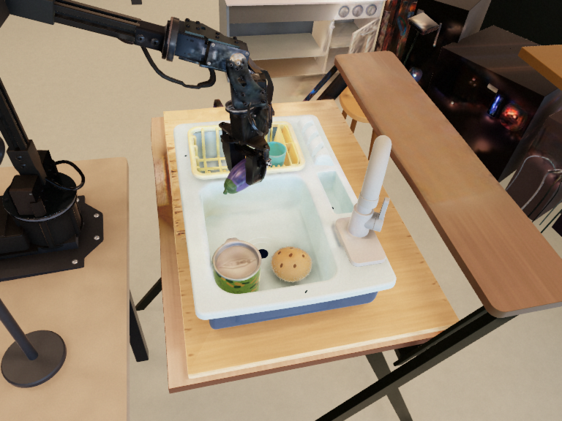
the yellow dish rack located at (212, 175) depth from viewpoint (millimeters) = 690
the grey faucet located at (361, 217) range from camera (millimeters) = 598
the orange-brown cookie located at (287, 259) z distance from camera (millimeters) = 629
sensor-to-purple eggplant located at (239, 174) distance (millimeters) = 622
